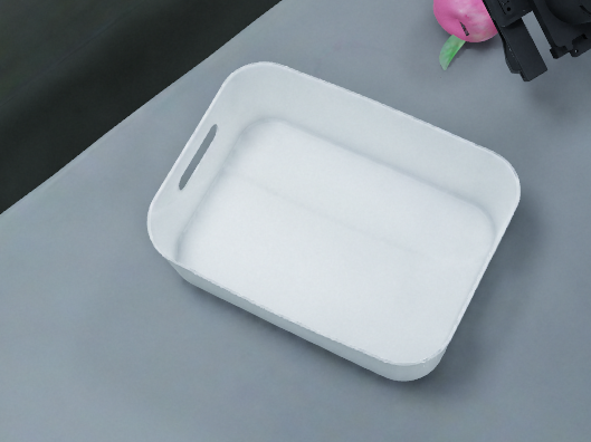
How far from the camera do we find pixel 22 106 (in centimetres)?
135.1

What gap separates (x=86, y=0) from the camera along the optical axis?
1.290m

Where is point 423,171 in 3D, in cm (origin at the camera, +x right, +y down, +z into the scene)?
(11.7, -4.5, 111.3)

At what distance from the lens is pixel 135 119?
3.855ft

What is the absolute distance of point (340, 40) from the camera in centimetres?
119.7

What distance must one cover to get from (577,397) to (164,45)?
680 millimetres

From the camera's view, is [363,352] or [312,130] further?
[312,130]

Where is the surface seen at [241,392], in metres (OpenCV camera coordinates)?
(-0.047, 0.149, 1.063)

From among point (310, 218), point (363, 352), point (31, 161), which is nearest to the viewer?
point (363, 352)

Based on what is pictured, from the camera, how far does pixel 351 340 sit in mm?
1072

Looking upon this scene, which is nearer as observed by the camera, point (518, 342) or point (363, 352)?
point (363, 352)

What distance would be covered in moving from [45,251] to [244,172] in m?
0.198

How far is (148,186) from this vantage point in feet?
3.761

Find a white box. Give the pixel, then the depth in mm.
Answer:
[358,181], 1132 mm

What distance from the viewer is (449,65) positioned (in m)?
1.179

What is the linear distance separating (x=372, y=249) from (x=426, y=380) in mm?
129

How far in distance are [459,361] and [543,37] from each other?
1.107 feet

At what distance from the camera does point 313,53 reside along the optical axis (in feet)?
3.914
